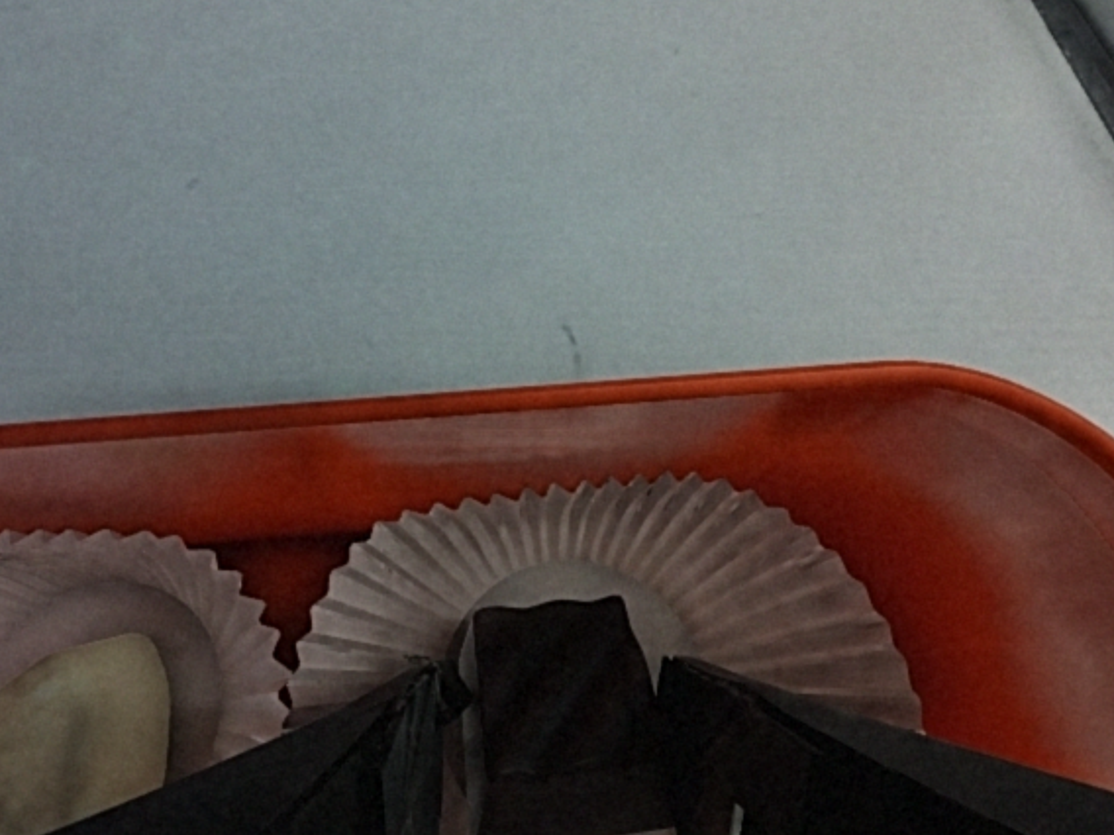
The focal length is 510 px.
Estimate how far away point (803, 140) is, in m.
0.139
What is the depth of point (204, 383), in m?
0.115
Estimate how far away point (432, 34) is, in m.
0.157
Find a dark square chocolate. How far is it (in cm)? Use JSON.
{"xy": [567, 741], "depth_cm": 5.8}
